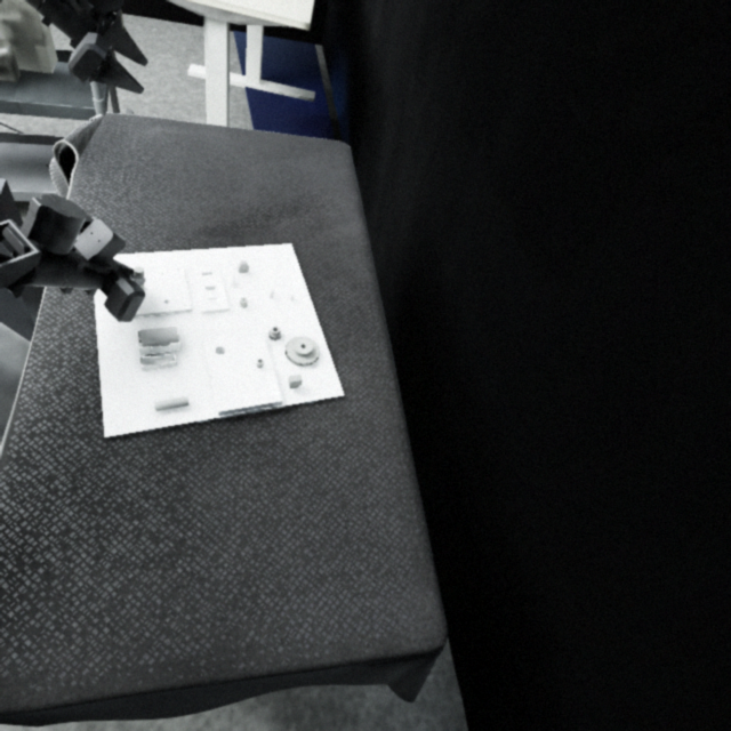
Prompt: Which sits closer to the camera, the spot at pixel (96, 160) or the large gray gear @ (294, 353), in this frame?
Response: The large gray gear @ (294, 353).

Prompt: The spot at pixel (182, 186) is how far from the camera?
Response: About 113.2 cm.

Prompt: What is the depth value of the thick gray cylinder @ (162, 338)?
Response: About 86.0 cm.

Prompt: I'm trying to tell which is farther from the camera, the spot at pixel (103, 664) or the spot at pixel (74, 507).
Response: The spot at pixel (74, 507).

